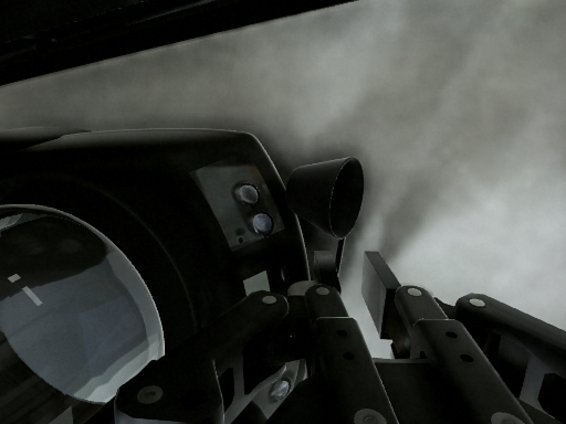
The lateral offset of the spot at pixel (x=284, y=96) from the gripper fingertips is 0.028 metres to the left.
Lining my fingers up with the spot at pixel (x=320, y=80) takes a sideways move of 0.012 metres to the left.
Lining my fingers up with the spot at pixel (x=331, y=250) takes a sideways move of 0.005 metres to the left.
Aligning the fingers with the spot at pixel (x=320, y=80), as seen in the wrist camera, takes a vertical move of 0.084 metres up.
